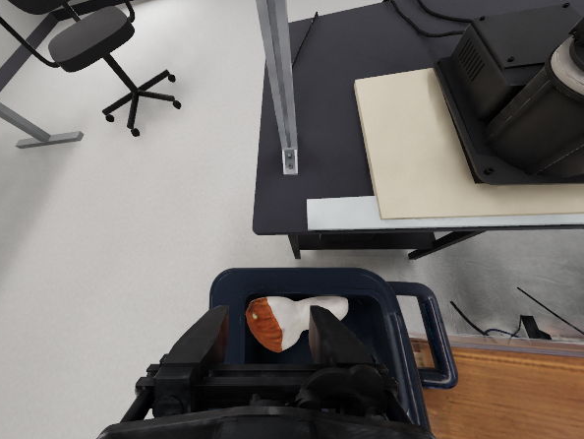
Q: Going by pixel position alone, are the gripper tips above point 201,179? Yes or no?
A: No.
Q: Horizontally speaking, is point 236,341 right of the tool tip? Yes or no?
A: No.
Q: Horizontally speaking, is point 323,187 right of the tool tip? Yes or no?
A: Yes.
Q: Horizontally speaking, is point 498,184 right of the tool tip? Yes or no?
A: Yes.
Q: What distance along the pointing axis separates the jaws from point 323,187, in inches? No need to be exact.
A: 5 in.
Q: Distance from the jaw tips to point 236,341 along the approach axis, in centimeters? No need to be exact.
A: 3 cm.
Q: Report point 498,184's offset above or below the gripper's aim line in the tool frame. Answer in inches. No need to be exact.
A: Up 4 in.
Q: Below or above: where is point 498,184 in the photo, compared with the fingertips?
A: Above.
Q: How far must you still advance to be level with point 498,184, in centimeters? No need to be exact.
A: 7 cm.
